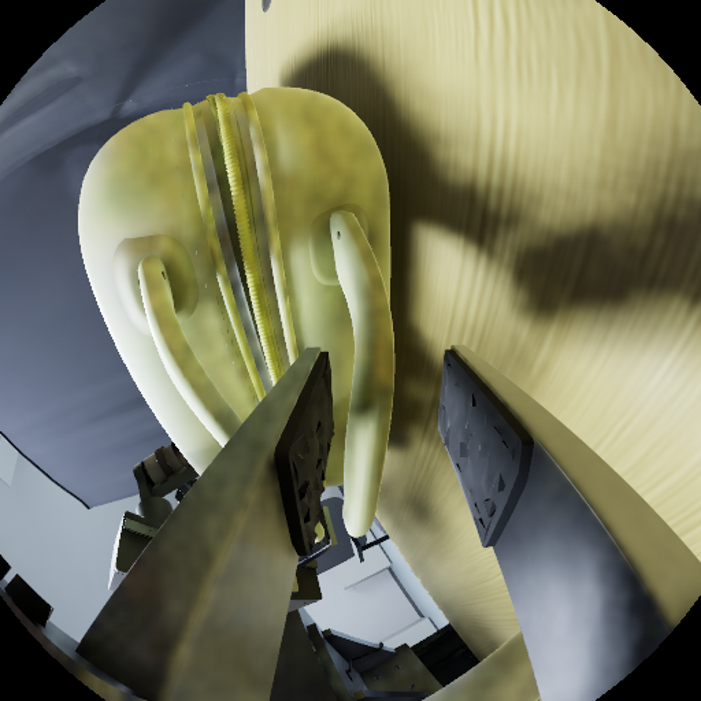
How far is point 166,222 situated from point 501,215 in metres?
0.115

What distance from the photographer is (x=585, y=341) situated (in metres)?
0.071

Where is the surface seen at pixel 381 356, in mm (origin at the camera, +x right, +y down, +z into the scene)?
(8, 2, 73)

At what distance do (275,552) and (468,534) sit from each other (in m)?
0.189

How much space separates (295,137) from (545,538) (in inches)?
4.76

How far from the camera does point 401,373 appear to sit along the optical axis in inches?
7.37

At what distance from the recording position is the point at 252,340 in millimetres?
119

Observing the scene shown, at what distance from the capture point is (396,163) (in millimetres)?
122

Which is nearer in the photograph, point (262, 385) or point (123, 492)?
point (262, 385)

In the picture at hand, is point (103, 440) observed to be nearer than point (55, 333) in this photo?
No

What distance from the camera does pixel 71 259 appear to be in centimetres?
54.8

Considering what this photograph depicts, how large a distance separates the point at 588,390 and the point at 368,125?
0.522 feet

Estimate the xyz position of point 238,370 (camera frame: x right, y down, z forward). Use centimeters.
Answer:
(-4.9, 0.9, 12.2)

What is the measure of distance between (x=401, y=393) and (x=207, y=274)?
14.4 cm

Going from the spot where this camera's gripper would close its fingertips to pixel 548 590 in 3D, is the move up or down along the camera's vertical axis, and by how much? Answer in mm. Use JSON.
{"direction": "down", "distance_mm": 18}

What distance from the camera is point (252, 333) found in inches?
4.60

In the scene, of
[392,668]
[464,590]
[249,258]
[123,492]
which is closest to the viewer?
[249,258]

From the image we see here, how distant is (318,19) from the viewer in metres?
0.111

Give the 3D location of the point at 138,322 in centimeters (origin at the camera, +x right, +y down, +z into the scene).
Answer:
(-7.9, -1.0, 9.0)

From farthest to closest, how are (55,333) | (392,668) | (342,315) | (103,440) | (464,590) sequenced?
(103,440) → (55,333) → (392,668) → (464,590) → (342,315)

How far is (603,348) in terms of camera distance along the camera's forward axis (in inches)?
2.56

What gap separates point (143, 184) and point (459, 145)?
0.115 m

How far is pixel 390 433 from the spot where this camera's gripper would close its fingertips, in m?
0.168

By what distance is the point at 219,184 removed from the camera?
3.43 inches

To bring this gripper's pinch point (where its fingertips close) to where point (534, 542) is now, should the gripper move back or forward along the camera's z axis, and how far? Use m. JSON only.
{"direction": "back", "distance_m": 0.050}

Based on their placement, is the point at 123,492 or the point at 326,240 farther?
the point at 123,492

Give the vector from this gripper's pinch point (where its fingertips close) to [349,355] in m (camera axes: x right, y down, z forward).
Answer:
(-0.010, -0.009, 0.055)
